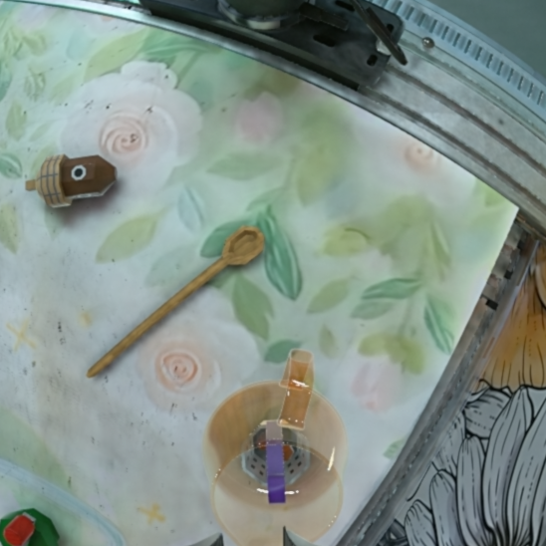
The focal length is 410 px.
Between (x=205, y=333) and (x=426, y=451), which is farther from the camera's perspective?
(x=426, y=451)

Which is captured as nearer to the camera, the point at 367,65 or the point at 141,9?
the point at 367,65

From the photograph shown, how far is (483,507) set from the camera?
0.770 ft

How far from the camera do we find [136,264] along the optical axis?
0.936 feet

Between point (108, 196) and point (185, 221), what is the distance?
64 millimetres

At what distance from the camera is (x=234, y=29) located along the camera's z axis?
0.894 feet

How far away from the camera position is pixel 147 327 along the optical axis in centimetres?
27.9

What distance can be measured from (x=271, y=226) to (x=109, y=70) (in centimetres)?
18.5

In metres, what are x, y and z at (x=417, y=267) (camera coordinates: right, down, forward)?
(0.106, -0.006, 0.287)

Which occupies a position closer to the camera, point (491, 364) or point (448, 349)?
point (448, 349)

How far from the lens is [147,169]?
0.285 metres

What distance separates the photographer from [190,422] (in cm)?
28.6

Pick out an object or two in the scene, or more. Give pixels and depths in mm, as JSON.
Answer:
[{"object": "spoon", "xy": [233, 249], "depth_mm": 282}, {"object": "acorn", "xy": [71, 182], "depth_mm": 255}]

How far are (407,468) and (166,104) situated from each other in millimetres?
381

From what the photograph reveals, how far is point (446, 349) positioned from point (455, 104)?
19.8 cm

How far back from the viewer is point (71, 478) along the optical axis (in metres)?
0.285

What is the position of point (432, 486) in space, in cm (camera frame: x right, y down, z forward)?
(14.6, 18.5, 30.9)

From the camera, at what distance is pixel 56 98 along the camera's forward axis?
0.284 metres
